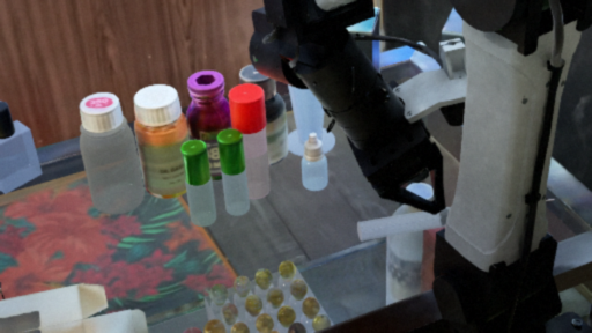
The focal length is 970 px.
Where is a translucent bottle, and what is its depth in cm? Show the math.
Position in the image: (115, 163)
Opposite edges: (85, 172), (138, 161)
Size in the image = √((138 − 85)² + (172 − 161)²) = 54 px
True size ≈ 5.4 cm
Depth = focal length × true size / size in the image = 970 × 5.4 / 54 = 97.0 cm
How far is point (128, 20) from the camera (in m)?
2.47
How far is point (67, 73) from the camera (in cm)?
247.6
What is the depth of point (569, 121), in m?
2.08
